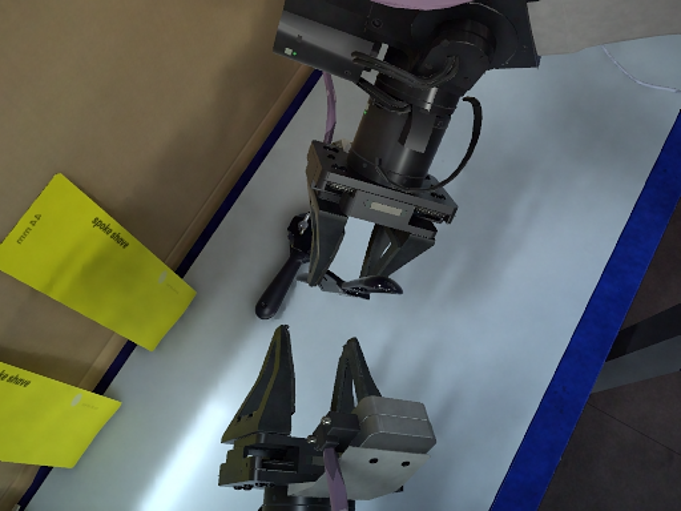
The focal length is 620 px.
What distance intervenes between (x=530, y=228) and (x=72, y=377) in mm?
490

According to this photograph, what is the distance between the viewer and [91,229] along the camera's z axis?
0.47 m

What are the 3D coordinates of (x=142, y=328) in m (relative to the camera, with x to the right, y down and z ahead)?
(-0.191, 0.070, 0.599)

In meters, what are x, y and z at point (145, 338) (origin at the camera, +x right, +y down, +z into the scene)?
(-0.193, 0.082, 0.612)

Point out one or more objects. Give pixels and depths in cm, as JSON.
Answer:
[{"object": "yellow card", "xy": [44, 418], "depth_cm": 52.6}, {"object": "black spokeshave", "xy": [299, 222], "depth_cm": 65.4}]

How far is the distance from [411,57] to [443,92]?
0.138 ft

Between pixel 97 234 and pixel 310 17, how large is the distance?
24.1 cm

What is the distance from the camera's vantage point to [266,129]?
709 mm

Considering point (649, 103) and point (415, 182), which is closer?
point (415, 182)

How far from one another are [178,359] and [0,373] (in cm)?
20.0

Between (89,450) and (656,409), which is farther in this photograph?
(656,409)

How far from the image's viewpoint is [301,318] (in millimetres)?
644

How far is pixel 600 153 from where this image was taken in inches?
27.39

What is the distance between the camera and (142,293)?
0.57m

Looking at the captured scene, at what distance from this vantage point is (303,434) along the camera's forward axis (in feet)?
2.00

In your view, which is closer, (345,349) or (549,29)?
(549,29)

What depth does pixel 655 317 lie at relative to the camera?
33.17 inches

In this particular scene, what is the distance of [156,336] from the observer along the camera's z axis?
627mm
